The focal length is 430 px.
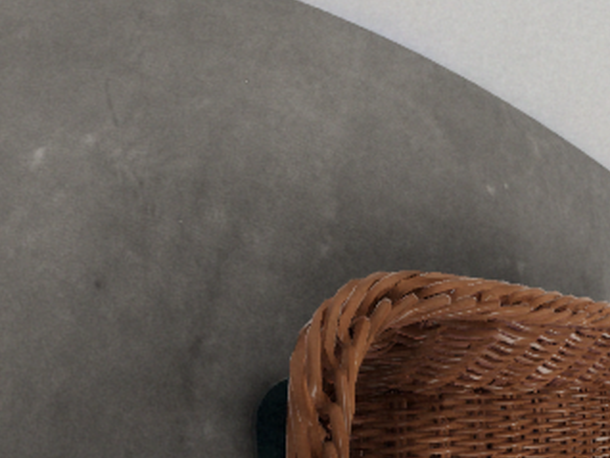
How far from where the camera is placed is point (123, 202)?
22.1 centimetres

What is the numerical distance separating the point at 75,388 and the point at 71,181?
11.0cm

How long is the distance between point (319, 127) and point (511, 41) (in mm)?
205

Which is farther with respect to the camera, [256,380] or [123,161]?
[123,161]

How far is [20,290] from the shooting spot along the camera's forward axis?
7.20 inches

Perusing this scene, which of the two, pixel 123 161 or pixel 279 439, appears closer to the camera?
pixel 279 439

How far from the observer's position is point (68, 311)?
0.617 feet

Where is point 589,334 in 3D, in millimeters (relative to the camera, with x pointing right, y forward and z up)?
(116, 143, -42)

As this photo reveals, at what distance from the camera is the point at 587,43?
0.30 m

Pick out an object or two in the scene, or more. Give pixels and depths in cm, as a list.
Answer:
- brown wicker basket (472,399): 16.5 cm

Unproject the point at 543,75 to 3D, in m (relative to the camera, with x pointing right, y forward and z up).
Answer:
(0.226, 0.351, 0.153)

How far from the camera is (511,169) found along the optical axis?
348 millimetres

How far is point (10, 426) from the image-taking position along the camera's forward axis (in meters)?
0.15

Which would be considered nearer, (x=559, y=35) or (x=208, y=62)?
(x=208, y=62)

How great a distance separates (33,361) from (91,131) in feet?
0.44

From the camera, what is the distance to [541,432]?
0.555 ft

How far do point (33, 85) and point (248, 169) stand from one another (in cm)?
15.5

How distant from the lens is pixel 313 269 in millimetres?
243
